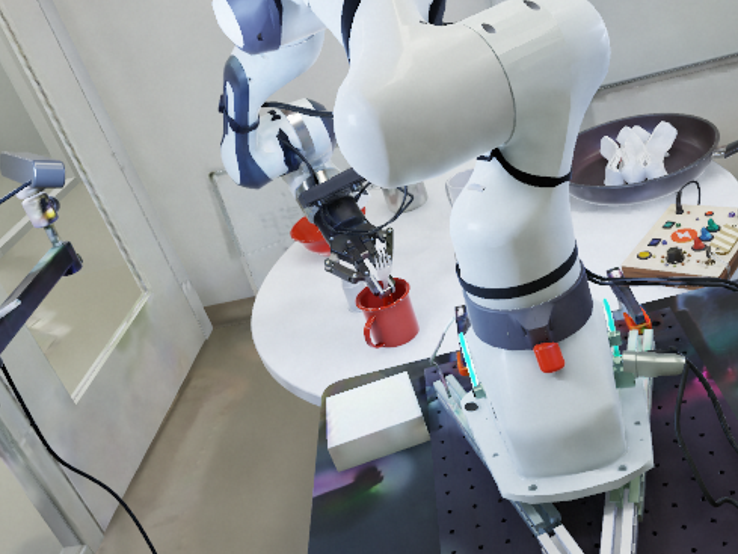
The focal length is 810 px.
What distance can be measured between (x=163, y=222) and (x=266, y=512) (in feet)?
4.00

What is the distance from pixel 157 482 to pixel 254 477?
33.2 centimetres

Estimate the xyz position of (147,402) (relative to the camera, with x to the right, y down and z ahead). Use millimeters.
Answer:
(-714, 403, 2631)

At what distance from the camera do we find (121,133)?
277.7cm

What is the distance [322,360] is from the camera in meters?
1.34

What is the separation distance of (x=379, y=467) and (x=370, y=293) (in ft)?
1.52

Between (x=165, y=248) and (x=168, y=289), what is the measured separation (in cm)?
15.1

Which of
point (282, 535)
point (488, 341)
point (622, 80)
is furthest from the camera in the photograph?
point (622, 80)

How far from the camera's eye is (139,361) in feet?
8.65

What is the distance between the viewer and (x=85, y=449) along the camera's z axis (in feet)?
7.53

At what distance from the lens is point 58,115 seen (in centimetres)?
249.6

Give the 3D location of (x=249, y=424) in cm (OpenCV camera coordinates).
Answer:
(-37.1, 46.0, 253.8)

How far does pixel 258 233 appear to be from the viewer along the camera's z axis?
286.8 cm

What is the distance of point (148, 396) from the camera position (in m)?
2.65

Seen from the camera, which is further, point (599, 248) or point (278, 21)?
point (599, 248)

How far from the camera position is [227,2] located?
86.0 centimetres

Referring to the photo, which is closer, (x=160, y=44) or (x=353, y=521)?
(x=353, y=521)
